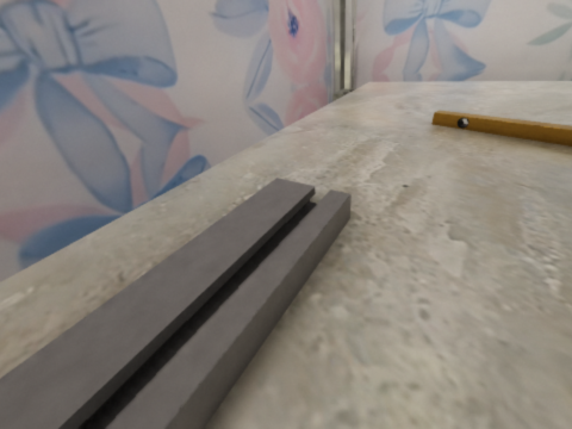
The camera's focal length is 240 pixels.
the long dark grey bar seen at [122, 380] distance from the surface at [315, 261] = 5.0 centimeters
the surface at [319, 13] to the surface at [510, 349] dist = 42.7 centimeters
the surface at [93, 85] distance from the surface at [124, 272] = 12.9 centimeters
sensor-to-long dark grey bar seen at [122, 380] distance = 4.9 centimeters
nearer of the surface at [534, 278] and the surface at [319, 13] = the surface at [534, 278]
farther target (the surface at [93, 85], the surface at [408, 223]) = the surface at [93, 85]
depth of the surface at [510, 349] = 4.7 centimeters
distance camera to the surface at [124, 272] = 8.9 centimeters
